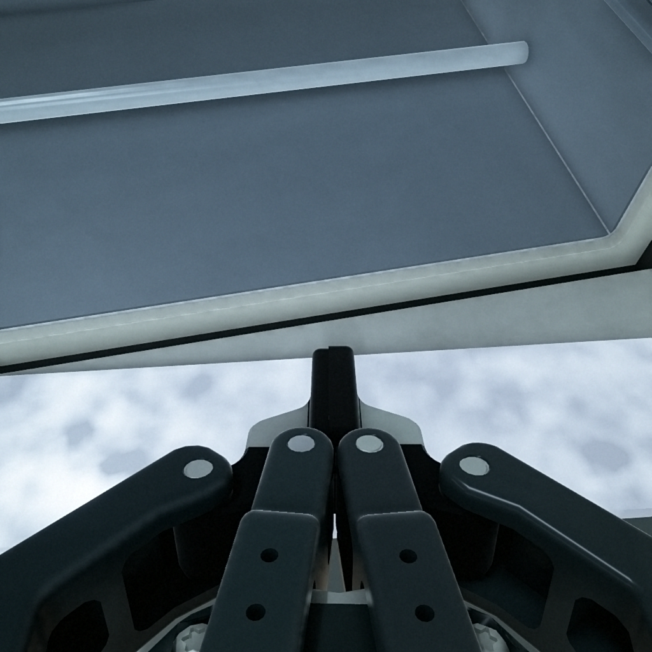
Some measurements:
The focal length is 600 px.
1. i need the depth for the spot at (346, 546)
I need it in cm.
It's about 11.8 cm away.
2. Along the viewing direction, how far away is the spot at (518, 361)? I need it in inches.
About 6.7 in from the camera.
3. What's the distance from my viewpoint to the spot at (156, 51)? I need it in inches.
Roughly 10.5 in.
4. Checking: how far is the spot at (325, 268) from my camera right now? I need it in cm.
Depth: 19.6 cm.
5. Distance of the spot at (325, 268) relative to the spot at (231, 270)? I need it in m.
Roughly 0.031 m in a straight line.
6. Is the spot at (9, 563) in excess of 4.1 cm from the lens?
yes
